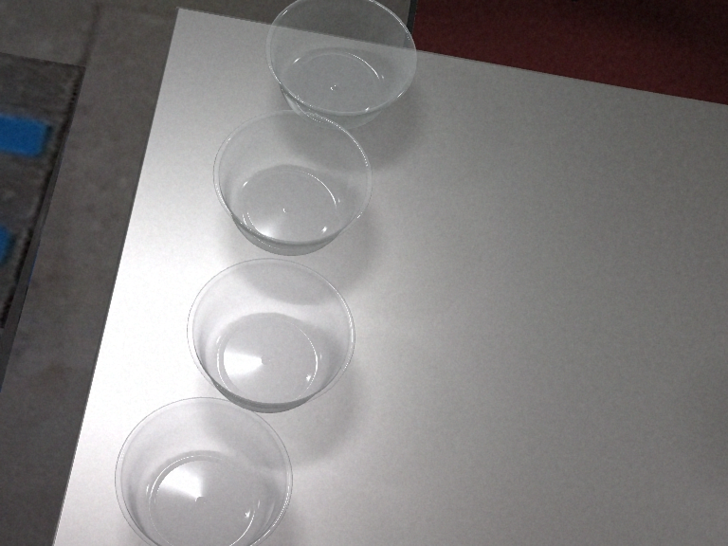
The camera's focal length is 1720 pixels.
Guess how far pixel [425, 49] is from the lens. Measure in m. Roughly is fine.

1.9

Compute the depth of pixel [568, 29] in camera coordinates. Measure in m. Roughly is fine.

1.9

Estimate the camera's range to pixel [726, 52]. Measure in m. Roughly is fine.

1.9

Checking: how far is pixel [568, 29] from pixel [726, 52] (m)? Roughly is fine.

0.2

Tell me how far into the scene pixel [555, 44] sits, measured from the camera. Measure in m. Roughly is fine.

1.9

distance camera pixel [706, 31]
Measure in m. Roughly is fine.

1.9

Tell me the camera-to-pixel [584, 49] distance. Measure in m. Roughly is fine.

1.9

